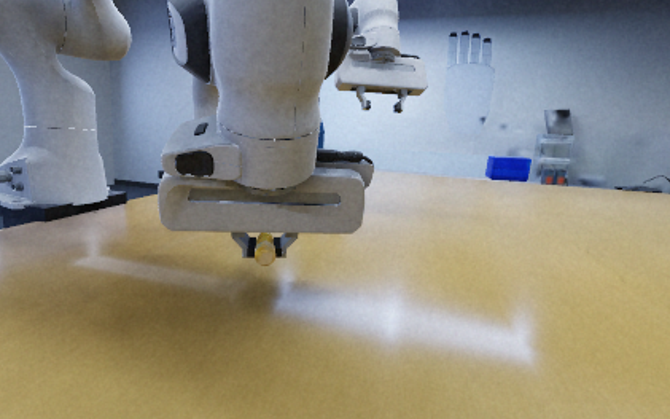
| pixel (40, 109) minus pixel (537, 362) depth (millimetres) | 226 |
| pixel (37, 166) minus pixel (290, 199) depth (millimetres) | 216 |
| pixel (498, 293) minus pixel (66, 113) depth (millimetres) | -129 |
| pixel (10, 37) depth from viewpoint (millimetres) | 461 |
